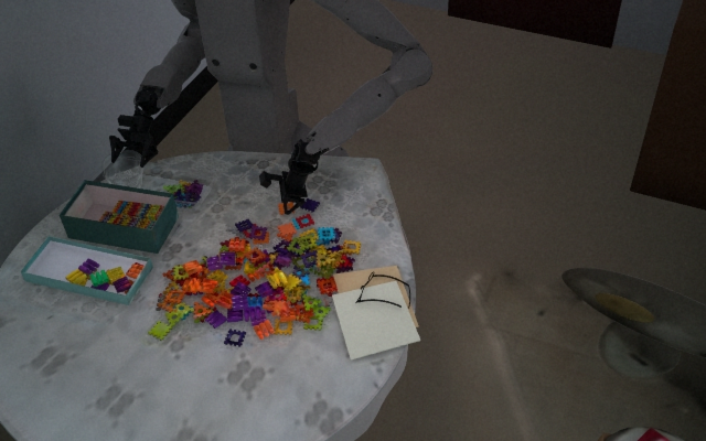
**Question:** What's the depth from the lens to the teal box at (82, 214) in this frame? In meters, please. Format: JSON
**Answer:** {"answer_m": 2.51}

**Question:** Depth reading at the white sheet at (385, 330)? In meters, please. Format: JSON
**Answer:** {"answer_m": 2.16}

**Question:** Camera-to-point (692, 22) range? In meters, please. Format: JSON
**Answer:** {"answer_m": 2.99}

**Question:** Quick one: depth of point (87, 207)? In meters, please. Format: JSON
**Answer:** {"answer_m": 2.53}

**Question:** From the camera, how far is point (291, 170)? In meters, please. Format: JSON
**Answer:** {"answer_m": 2.38}

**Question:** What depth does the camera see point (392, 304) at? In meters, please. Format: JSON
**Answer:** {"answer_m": 2.22}

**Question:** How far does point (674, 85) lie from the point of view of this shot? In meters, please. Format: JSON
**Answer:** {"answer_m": 3.14}

